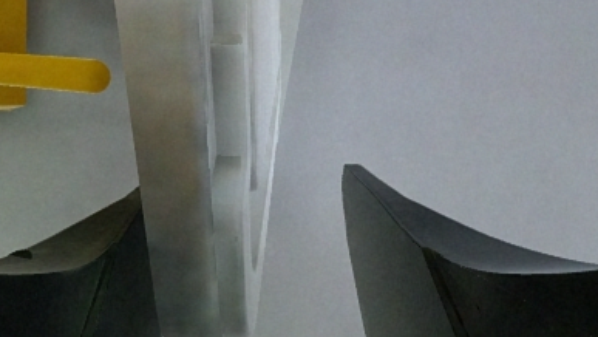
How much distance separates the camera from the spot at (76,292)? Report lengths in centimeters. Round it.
Close to 7 cm.
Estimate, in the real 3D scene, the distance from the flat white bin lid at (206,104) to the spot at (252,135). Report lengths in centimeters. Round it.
My estimate is 4 cm.
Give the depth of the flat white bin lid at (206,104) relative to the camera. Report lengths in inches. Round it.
Approximately 3 in.
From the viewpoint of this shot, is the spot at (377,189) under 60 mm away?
No.
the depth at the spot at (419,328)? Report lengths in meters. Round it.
About 0.09 m from the camera.
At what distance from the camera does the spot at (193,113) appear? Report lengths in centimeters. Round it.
Its depth is about 7 cm.
